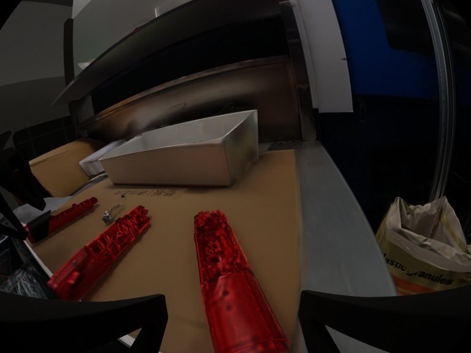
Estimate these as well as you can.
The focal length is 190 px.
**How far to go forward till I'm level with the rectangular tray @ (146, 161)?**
Approx. 9.9 inches.

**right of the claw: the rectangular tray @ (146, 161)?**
No.

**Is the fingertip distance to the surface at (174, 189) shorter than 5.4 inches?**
No.

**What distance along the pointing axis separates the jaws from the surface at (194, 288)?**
Approx. 2.3 inches.

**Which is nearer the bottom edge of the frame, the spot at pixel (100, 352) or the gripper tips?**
The spot at pixel (100, 352).

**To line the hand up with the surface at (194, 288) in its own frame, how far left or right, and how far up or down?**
Left: 1.2 inches, down: 0.9 inches.

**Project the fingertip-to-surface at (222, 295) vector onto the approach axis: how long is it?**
Approx. 0.6 inches.

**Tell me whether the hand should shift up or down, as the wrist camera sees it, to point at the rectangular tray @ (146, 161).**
Up.

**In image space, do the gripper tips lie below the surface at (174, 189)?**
Yes.

